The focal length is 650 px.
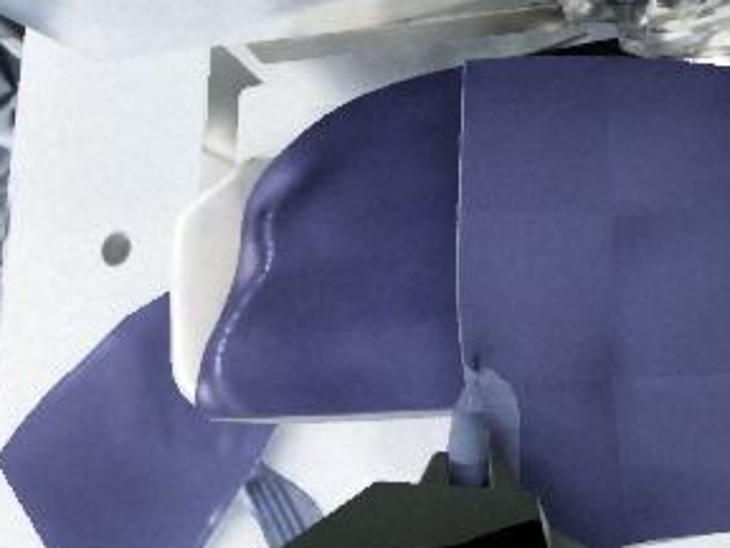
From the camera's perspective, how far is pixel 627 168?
146mm

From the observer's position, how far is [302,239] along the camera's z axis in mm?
195

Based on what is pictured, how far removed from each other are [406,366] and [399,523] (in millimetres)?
156

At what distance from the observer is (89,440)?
1.173 feet

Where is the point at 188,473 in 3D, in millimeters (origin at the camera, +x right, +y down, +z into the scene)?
(-82, 98, 319)

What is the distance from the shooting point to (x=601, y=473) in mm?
135

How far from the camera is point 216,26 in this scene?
13.6 centimetres

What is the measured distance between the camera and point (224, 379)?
18.9cm

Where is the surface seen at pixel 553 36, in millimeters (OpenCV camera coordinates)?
(53, -64, 182)

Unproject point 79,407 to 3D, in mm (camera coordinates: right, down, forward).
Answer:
(-147, 74, 366)

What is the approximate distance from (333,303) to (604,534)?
9.5 cm

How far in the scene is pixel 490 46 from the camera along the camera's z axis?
0.19 meters

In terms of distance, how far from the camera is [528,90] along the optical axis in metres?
0.15

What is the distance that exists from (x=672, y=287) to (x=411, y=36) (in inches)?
3.51

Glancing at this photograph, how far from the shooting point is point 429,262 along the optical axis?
0.579ft

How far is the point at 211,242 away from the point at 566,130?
4.59 inches
